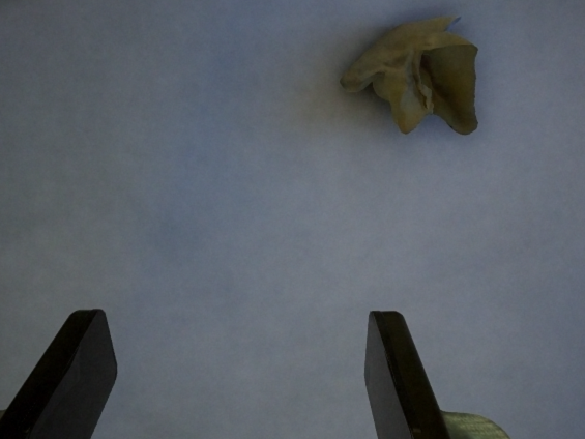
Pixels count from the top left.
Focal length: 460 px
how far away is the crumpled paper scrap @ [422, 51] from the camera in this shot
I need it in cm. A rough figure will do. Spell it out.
nineteen centimetres

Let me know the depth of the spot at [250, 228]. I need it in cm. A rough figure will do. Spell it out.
twenty-two centimetres

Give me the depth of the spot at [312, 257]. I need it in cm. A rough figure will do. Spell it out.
twenty-three centimetres

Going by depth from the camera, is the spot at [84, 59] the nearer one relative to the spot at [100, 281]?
yes

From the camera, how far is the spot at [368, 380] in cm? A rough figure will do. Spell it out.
eleven centimetres

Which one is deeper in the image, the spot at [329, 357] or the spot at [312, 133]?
the spot at [329, 357]

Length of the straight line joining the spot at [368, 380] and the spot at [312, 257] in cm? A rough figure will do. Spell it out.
twelve centimetres

